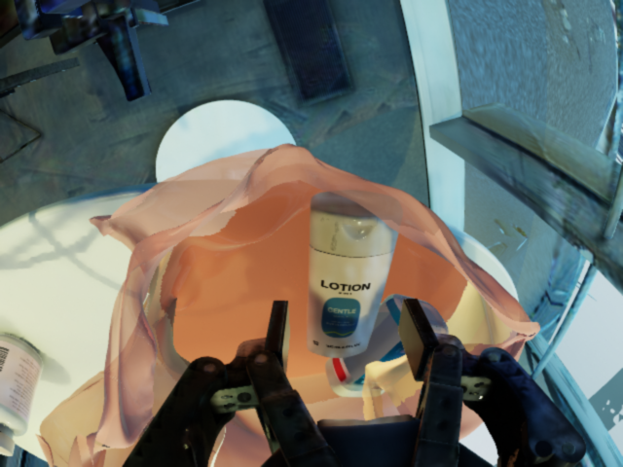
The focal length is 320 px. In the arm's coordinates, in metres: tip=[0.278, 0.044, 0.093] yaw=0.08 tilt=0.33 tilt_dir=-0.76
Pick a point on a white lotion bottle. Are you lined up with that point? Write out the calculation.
White lotion bottle: pixel (339, 310)
Spot straight below the gripper: (335, 288)
Gap right in the image: about 0.003 m
Gap up in the image: about -0.018 m
Image right, in the arm's axes = (cos(yaw), sin(yaw)) = (cos(0.08), sin(0.08)) = (0.997, 0.080)
Image up, in the arm's axes = (-sin(yaw), cos(yaw)) = (-0.080, 0.997)
Move = gap right * image right + gap up * image up = 0.003 * (0.997, 0.080) + (-0.018) * (-0.080, 0.997) = (0.004, -0.018) m
Target = tip + move = (0.278, 0.044) + (0.004, -0.018) = (0.282, 0.026) m
Distance to move = sqrt(0.004^2 + (-0.018)^2) = 0.018 m
Lined up (within 0.02 m)? 0.018 < 0.02, so yes
